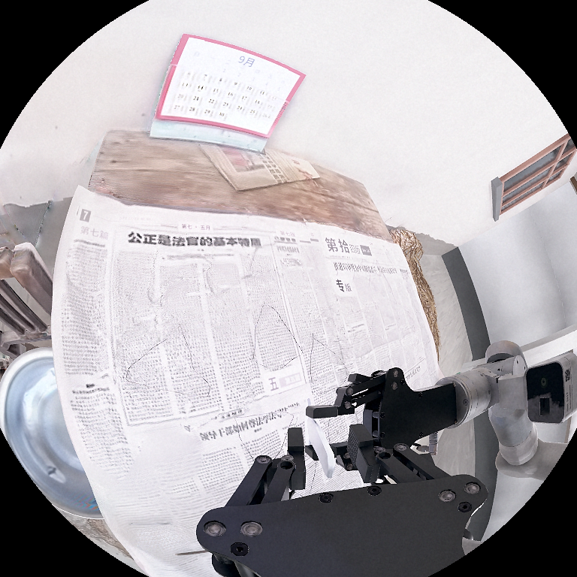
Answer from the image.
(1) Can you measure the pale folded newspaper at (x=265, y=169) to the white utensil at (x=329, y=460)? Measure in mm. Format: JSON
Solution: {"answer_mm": 471}
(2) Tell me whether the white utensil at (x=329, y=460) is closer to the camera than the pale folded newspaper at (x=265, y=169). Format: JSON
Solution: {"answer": true}
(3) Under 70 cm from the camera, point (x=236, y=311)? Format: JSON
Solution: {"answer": true}
